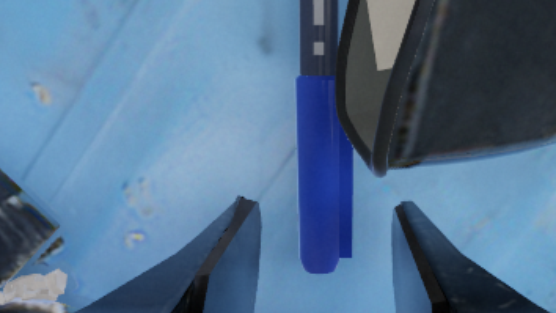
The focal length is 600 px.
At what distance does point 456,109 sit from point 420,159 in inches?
0.53

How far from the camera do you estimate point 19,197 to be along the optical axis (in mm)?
166

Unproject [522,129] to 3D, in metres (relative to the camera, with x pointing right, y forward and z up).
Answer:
(0.043, 0.102, 0.005)

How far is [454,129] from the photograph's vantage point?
101 millimetres

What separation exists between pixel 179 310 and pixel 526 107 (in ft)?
0.212

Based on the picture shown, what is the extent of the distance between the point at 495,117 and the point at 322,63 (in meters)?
0.055

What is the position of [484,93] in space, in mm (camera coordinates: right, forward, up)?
(34, 97, 10)

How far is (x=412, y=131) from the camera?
102mm

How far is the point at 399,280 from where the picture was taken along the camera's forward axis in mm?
130

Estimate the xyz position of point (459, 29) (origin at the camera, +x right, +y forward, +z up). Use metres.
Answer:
(0.028, 0.092, 0.020)

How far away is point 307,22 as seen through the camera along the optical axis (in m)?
0.145

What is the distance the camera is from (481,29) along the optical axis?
0.301 ft

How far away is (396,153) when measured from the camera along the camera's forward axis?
0.106 m

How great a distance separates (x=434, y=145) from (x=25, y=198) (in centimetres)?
11.4

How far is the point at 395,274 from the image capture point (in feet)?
0.454

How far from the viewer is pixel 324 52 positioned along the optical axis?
5.72 inches
